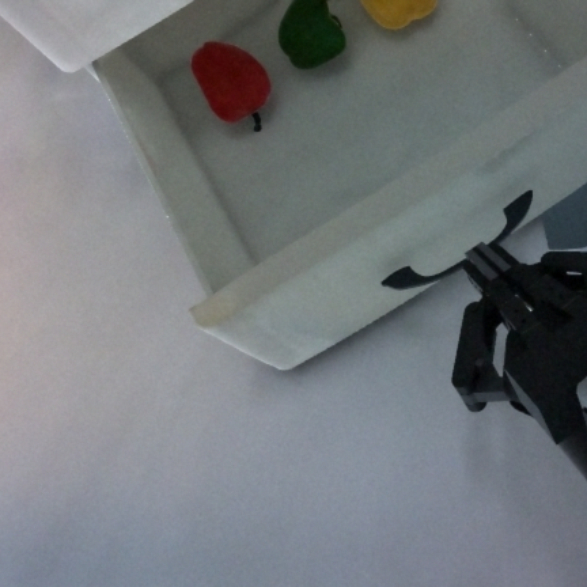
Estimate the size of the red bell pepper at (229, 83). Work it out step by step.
True span ≈ 7.6 cm
Endpoints: (191, 71), (268, 95)
Span in pixels = √((268 − 191)² + (95 − 71)²) = 81 px
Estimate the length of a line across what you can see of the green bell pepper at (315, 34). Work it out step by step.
True span ≈ 6.4 cm
Endpoints: (278, 34), (345, 34)
Span in pixels = 345 − 278 = 67 px
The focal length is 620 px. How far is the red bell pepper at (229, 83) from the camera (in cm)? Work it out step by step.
Distance from the camera = focal length × true span ÷ span in pixels = 620 × 7.6 ÷ 81 = 58.2 cm
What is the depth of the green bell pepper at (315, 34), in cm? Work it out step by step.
Distance from the camera = focal length × true span ÷ span in pixels = 620 × 6.4 ÷ 67 = 59.2 cm
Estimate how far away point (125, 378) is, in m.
0.594
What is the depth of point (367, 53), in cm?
61.3
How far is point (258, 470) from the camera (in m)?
0.539
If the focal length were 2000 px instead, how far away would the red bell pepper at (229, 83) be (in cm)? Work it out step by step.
Distance from the camera = focal length × true span ÷ span in pixels = 2000 × 7.6 ÷ 81 = 187.7 cm
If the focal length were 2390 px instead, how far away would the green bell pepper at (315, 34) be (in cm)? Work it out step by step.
Distance from the camera = focal length × true span ÷ span in pixels = 2390 × 6.4 ÷ 67 = 228.3 cm
